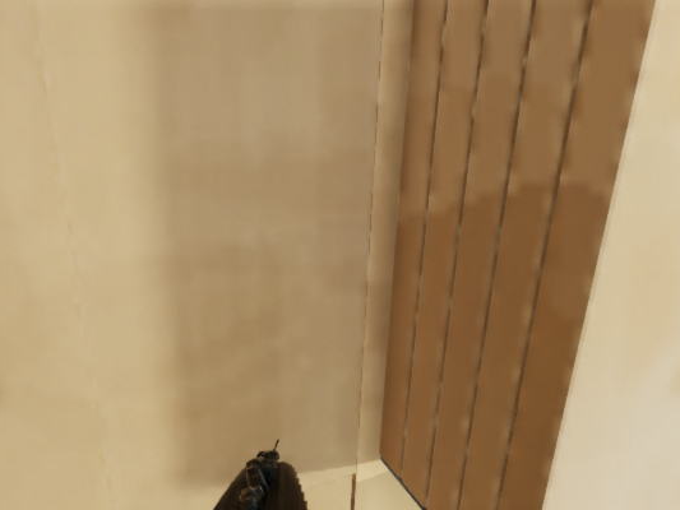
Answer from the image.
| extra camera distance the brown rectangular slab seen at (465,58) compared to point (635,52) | 1.0 inches |
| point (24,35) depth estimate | 3.6 inches |
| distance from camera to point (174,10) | 3.9 inches |
